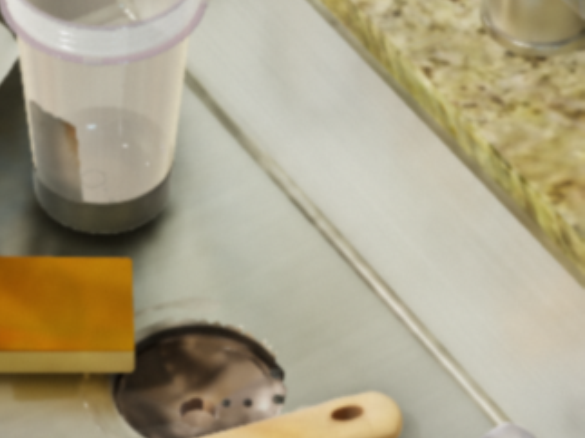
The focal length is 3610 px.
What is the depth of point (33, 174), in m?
1.893
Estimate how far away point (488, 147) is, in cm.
170.0
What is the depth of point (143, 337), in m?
1.839
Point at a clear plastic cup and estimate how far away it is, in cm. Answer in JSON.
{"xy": [102, 165], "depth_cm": 183.8}
